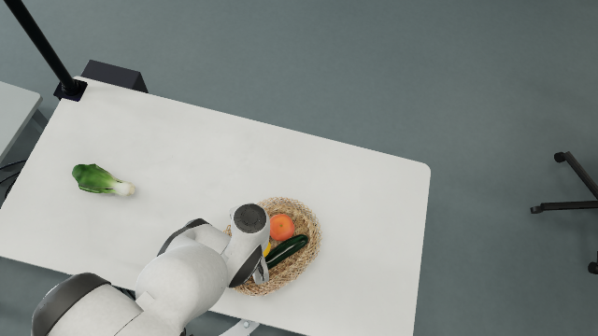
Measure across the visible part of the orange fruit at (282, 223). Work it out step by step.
Actual span ≈ 7.4 cm
Endpoints: (282, 213), (282, 240)
Span in the image = 240 - 213 = 27 px
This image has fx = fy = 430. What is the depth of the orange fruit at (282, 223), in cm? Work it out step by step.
Depth = focal length × actual span / span in the image = 430 × 7.4 / 27 = 117.9 cm
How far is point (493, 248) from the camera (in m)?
2.094
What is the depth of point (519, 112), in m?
2.439
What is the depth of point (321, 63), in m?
2.451
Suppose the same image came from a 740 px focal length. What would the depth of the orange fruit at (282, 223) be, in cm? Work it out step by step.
Depth = focal length × actual span / span in the image = 740 × 7.4 / 27 = 202.8 cm
